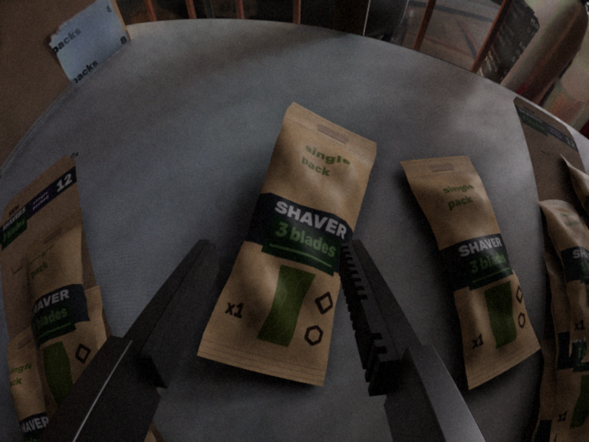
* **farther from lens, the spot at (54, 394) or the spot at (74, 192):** The spot at (74, 192)
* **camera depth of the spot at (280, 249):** 5.2 inches
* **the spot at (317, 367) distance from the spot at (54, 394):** 5.7 inches
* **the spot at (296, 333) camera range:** 5.0 inches
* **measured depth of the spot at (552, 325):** 5.2 inches
